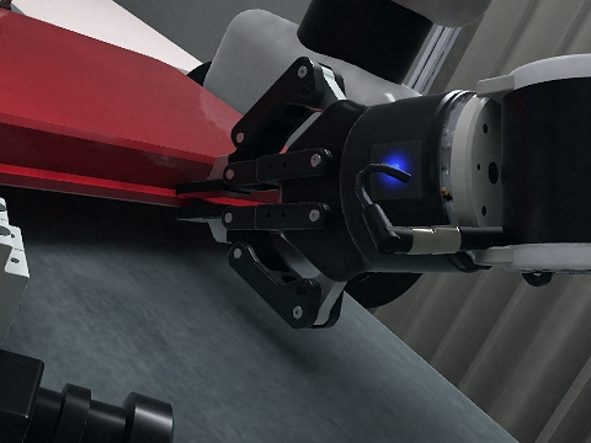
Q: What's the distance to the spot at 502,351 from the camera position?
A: 5.5 feet
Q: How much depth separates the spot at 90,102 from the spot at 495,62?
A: 4.6 feet
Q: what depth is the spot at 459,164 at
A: 0.9 feet
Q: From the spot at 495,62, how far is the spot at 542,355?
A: 2.3 feet
